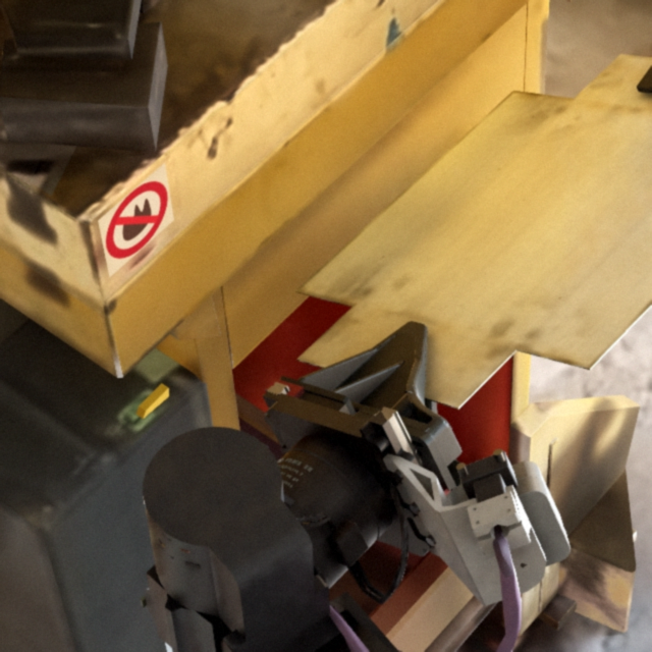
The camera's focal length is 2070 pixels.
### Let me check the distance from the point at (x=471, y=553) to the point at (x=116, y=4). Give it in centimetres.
29.0

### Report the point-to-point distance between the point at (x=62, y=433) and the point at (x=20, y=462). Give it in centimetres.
2.7

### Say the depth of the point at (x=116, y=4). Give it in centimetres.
92.6

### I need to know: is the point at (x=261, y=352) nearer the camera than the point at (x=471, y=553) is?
no

